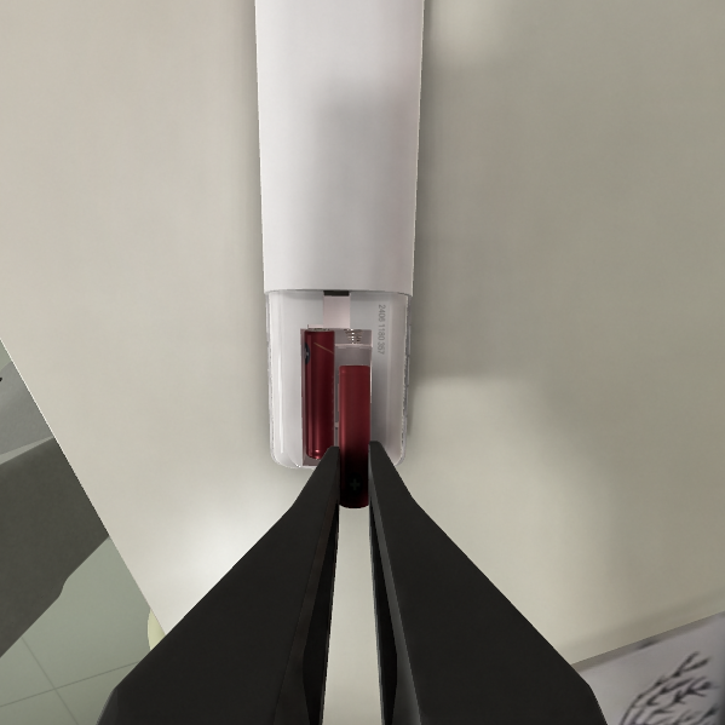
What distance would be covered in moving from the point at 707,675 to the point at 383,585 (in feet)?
0.596

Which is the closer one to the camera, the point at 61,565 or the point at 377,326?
the point at 377,326

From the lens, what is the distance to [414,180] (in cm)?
11.2

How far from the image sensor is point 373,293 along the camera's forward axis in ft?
0.376

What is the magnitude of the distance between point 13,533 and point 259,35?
570mm

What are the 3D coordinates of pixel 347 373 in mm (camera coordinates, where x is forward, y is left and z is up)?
(114, 4, -3)

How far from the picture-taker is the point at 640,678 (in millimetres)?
166

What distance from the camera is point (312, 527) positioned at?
0.239 feet

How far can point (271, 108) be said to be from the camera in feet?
0.338

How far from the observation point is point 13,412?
0.809 m

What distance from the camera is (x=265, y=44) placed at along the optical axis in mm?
101

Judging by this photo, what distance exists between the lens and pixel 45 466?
1.621 ft

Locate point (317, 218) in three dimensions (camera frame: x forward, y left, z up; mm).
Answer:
(106, 13, 41)

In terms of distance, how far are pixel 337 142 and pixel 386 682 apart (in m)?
0.130

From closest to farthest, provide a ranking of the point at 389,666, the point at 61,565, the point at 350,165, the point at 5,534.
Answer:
the point at 389,666 < the point at 350,165 < the point at 5,534 < the point at 61,565

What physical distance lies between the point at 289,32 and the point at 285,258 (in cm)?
5.8

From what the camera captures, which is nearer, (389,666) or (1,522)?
(389,666)
